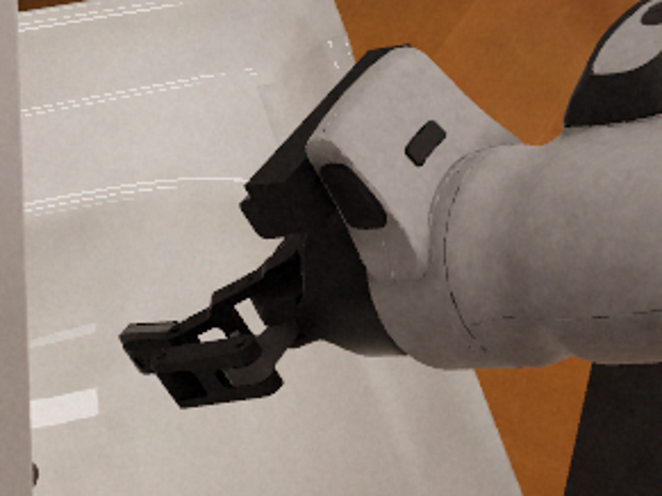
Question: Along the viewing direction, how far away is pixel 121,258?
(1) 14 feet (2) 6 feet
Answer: 2

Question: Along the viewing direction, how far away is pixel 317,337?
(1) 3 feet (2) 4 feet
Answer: 2

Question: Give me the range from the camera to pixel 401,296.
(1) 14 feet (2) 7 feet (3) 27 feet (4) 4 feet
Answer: 4

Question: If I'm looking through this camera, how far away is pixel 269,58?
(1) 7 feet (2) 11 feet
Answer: 1

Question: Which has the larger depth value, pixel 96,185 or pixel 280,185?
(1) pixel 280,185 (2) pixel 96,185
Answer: 2

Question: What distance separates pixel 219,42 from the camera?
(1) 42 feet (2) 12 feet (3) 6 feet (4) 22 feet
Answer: 3

